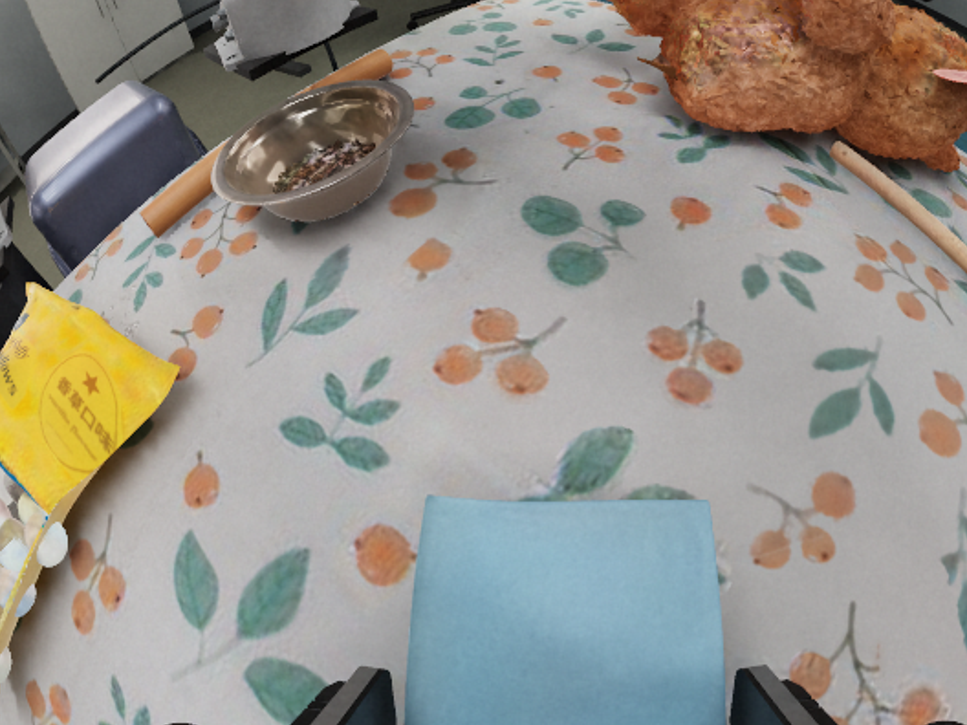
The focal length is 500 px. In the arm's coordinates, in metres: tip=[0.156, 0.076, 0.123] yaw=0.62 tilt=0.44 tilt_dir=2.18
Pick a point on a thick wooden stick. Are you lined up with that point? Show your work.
Thick wooden stick: pixel (160, 211)
Spot straight below the gripper: (561, 681)
Gap right in the image ≈ -0.280 m
Gap up in the image ≈ 0.241 m
Image right, in the arm's axes = (cos(yaw), sin(yaw)) = (cos(0.62), sin(0.62)) = (0.814, 0.581)
Image up, in the arm's axes = (-sin(yaw), cos(yaw)) = (-0.581, 0.814)
Move = gap right · image right + gap up · image up = -0.280 · (0.814, 0.581) + 0.241 · (-0.581, 0.814) = (-0.368, 0.033) m
New position = tip + move = (0.156, 0.076) + (-0.368, 0.033) = (-0.212, 0.109) m
Distance to move = √((-0.368)² + 0.033²) = 0.369 m
Lined up (within 0.02 m)? 0.369 ≥ 0.02, so no
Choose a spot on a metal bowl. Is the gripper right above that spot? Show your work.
Metal bowl: pixel (356, 107)
Spot straight below the gripper: (561, 681)
Gap right in the image ≈ -0.142 m
Gap up in the image ≈ 0.320 m
Image right, in the arm's axes = (cos(yaw), sin(yaw)) = (cos(0.62), sin(0.62)) = (0.814, 0.581)
Image up, in the arm's axes = (-sin(yaw), cos(yaw)) = (-0.581, 0.814)
Move = gap right · image right + gap up · image up = -0.142 · (0.814, 0.581) + 0.320 · (-0.581, 0.814) = (-0.302, 0.178) m
New position = tip + move = (0.156, 0.076) + (-0.302, 0.178) = (-0.146, 0.254) m
Distance to move = √((-0.302)² + 0.178²) = 0.351 m
Lined up (within 0.02 m)? 0.351 ≥ 0.02, so no
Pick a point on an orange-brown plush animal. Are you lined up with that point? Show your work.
Orange-brown plush animal: pixel (856, 59)
Spot straight below the gripper: (561, 681)
Gap right in the image ≈ 0.191 m
Gap up in the image ≈ 0.310 m
Image right, in the arm's axes = (cos(yaw), sin(yaw)) = (cos(0.62), sin(0.62)) = (0.814, 0.581)
Image up, in the arm's axes = (-sin(yaw), cos(yaw)) = (-0.581, 0.814)
Move = gap right · image right + gap up · image up = 0.191 · (0.814, 0.581) + 0.310 · (-0.581, 0.814) = (-0.025, 0.363) m
New position = tip + move = (0.156, 0.076) + (-0.025, 0.363) = (0.131, 0.439) m
Distance to move = √((-0.025)² + 0.363²) = 0.364 m
Lined up (within 0.02 m)? 0.364 ≥ 0.02, so no
